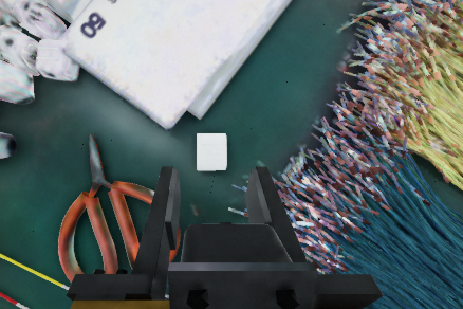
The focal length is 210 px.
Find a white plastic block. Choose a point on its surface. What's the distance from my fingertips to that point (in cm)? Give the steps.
Where the fingertips would meet: pixel (213, 184), depth ≈ 13.0 cm
White plastic block: pixel (207, 147), depth ≈ 15.8 cm
Ahead = object depth - fingertip depth = 15.8 - 13.0 = 2.8 cm
Right of the fingertips ≈ -0.3 cm
Down from the fingertips ≈ -2.5 cm
Total distance = sqrt(ahead^2 + right^2 + down^2) = sqrt(2.8^2 + (-0.3)^2 + (-2.5)^2) = 3.8 cm
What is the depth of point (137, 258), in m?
0.080
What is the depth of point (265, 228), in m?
0.053
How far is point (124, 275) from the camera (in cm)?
7.1
